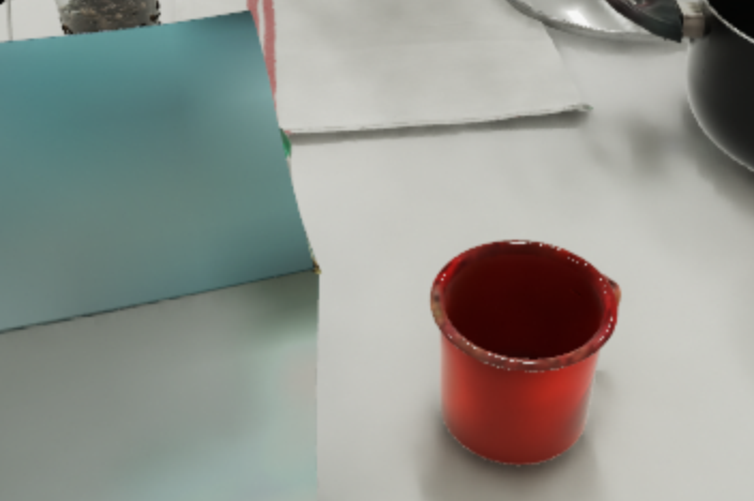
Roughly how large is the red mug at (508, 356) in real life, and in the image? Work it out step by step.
Real size ≈ 11.4 cm
Endpoints: (478, 455), (543, 241)
Apparent size = √((543 - 478)² + (455 - 241)²) = 224 px
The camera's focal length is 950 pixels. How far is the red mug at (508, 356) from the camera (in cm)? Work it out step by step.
Distance = focal length × real size / apparent size = 950 × 11.4 / 224 = 48.3 cm
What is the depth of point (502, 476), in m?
0.478
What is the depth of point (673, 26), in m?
0.652
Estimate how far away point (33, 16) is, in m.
0.881
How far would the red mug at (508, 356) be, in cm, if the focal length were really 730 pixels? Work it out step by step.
Distance = focal length × real size / apparent size = 730 × 11.4 / 224 = 37.2 cm
